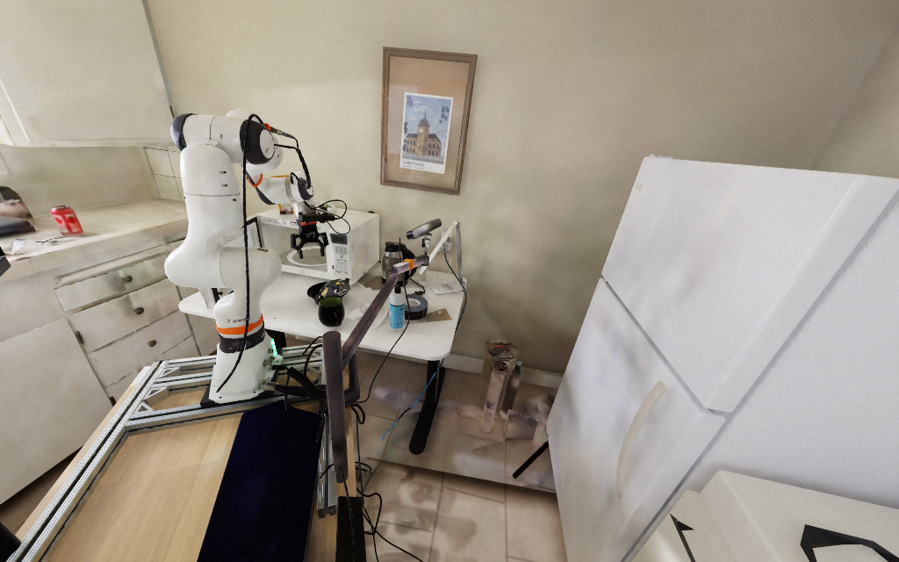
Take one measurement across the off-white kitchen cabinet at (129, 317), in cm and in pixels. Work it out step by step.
Physical size: about 18.8 cm
Endpoints: (119, 296), (135, 330)
Size in pixels = sqrt((135 - 119)^2 + (330 - 296)^2) = 38 px
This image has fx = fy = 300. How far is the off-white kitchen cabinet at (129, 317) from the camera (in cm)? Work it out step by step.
Distance from the camera = focal length * physical size / size in pixels = 300 * 18.8 / 38 = 148.4 cm
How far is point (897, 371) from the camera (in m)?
0.543
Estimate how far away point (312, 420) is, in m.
0.787
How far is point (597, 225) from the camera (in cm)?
161.5
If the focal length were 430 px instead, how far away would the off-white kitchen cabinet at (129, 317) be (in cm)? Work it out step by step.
Distance from the camera = focal length * physical size / size in pixels = 430 * 18.8 / 38 = 212.7 cm
